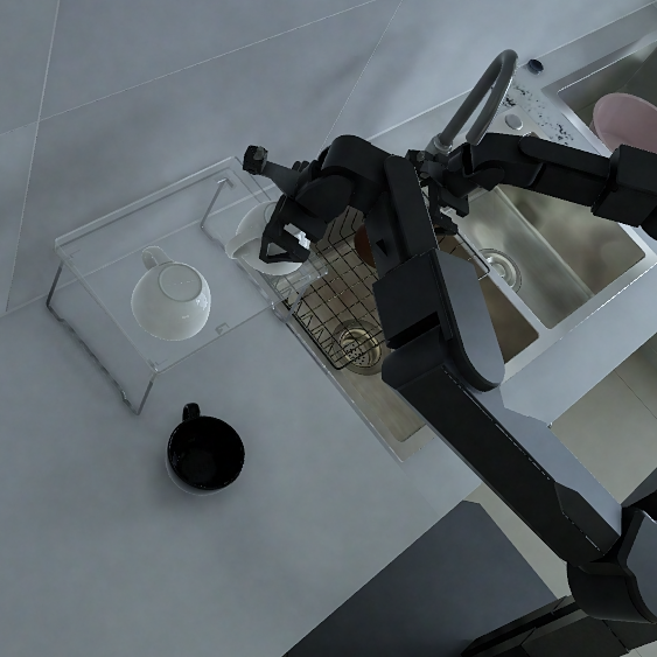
How far into the scene is the black mug at column 203, row 466, counting from the camera in feet? Roughly is fine. Return JSON.
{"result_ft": 4}
ok so the white mug at column 187, row 301 and the tap spout at column 507, row 58, which one is further away from the camera in this shot
Return JSON.
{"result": "tap spout"}
Give me the range from the camera to the surface at column 105, row 176. Report lengths in feet. Roughly is fine. Return JSON.
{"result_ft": 4}
How far is the clear acrylic shelf riser at column 216, row 209 from me, looking through this camera in feet? Roughly is fine. Return JSON.
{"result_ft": 5}
